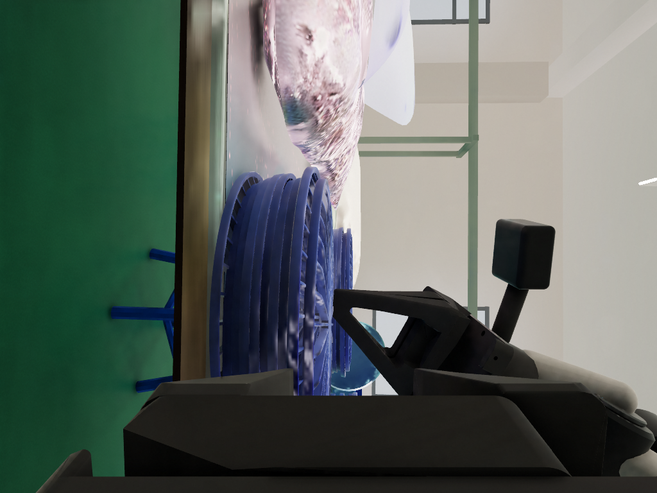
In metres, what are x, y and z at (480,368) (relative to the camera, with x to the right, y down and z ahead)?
(0.093, 0.075, 0.301)

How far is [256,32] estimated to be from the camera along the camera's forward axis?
11.03 inches

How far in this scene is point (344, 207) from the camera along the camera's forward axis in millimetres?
1008

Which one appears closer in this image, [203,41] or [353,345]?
[203,41]

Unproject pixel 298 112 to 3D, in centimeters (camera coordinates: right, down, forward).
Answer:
(-1.8, -8.1, 29.5)

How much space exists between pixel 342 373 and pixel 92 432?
127.0 centimetres

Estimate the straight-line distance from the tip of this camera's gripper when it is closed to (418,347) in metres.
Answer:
0.161

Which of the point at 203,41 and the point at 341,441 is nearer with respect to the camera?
the point at 341,441

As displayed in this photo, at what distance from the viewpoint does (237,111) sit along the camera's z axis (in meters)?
0.236

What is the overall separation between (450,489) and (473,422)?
1.8cm

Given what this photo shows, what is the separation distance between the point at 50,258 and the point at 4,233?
0.170 m

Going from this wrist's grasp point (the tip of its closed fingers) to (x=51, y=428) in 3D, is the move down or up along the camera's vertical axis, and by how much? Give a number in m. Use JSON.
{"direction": "down", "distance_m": 0.412}

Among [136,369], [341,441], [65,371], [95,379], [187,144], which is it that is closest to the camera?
[341,441]

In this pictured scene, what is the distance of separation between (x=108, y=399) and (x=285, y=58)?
1.532 meters

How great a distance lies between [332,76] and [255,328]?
16.7 cm

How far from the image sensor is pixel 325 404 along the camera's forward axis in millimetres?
88

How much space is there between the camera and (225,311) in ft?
0.653

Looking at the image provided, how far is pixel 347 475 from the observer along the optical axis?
0.074 meters

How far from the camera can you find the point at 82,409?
1377mm

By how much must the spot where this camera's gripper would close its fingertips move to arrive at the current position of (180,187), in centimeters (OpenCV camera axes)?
(-7.8, -7.6, 6.0)

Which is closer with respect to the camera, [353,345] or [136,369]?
[353,345]

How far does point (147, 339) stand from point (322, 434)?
1873 millimetres

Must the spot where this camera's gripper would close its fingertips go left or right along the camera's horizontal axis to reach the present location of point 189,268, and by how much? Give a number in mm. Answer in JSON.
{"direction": "left", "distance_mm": 69}

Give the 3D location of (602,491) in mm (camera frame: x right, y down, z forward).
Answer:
(37, 33, 66)

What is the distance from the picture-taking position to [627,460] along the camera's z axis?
301 mm

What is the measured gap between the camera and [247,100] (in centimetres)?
25.9

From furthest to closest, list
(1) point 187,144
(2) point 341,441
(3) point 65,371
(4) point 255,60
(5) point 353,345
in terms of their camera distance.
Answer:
1. (3) point 65,371
2. (5) point 353,345
3. (4) point 255,60
4. (1) point 187,144
5. (2) point 341,441
